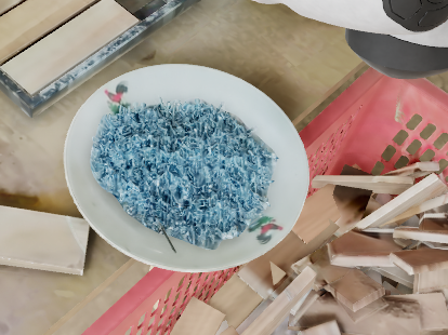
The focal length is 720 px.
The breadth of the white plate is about 22 centimeters.
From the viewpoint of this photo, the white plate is 63 centimeters away.
